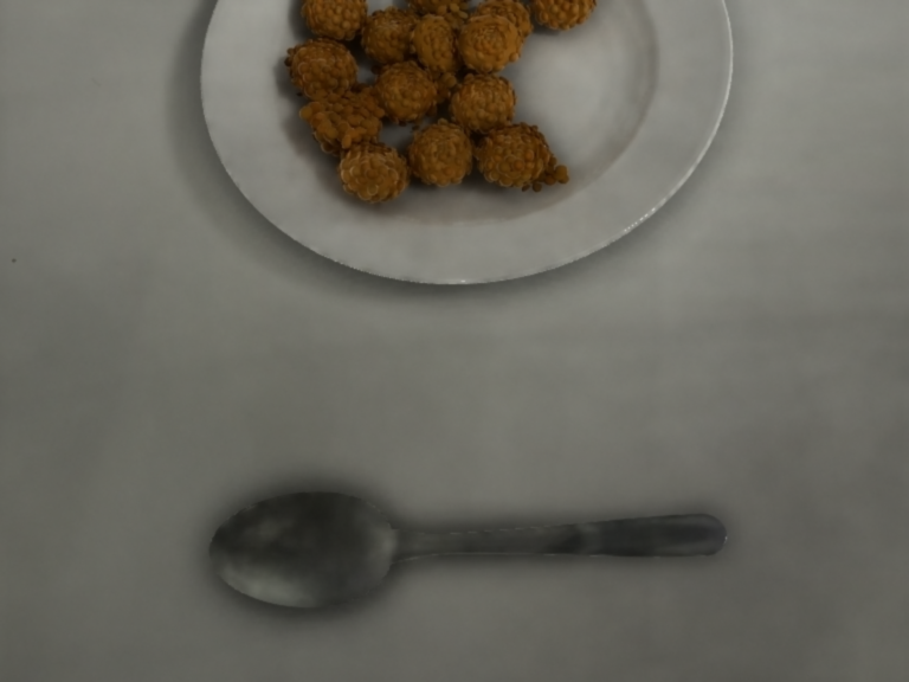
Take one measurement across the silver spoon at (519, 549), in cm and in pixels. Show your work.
Physical size: about 14.7 cm
Edges: (209, 549), (720, 549)
Size in the image = 720 - 209 = 511 px
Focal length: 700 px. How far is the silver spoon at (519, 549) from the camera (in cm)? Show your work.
Distance from the camera = focal length * physical size / size in the image = 700 * 14.7 / 511 = 20.1 cm
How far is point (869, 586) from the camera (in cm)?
20.2
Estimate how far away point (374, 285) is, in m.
0.243
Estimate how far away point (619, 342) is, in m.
0.231
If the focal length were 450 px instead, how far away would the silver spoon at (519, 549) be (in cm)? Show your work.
Distance from the camera = focal length * physical size / size in the image = 450 * 14.7 / 511 = 12.9 cm
